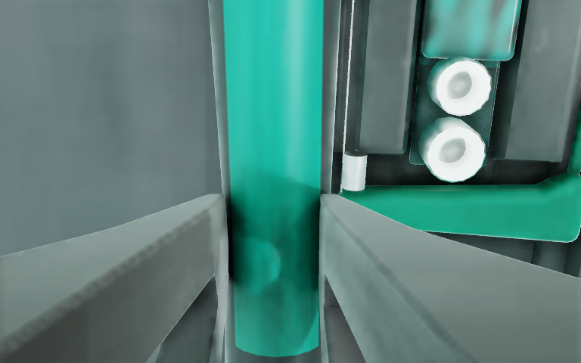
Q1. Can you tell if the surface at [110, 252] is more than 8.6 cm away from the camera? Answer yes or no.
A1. no

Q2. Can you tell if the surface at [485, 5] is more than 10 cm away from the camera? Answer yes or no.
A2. yes

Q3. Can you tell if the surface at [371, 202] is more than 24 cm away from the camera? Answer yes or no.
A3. no

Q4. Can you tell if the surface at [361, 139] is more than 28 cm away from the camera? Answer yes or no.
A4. no

